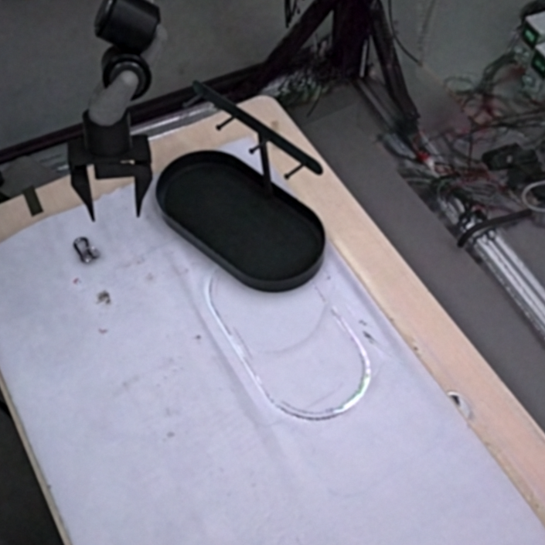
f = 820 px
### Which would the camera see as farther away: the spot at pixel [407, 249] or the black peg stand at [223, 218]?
the spot at pixel [407, 249]

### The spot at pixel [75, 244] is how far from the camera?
1.23 m

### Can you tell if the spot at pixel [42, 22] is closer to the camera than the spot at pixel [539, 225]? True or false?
false

